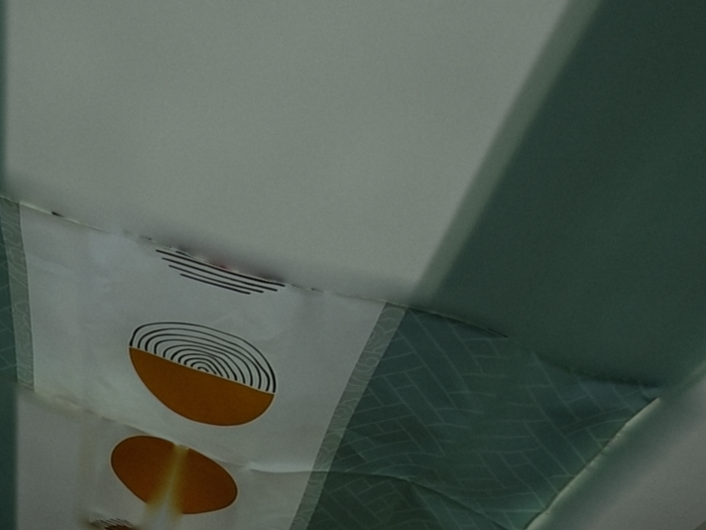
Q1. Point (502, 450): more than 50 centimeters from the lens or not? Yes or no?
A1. Yes

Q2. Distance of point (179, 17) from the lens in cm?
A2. 41.8 centimeters

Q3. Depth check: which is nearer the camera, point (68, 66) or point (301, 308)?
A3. Point (68, 66)

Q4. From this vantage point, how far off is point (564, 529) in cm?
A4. 74.2 centimeters

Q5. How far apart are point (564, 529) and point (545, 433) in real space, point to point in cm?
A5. 18.0 centimeters

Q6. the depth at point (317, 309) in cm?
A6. 56.3 centimeters

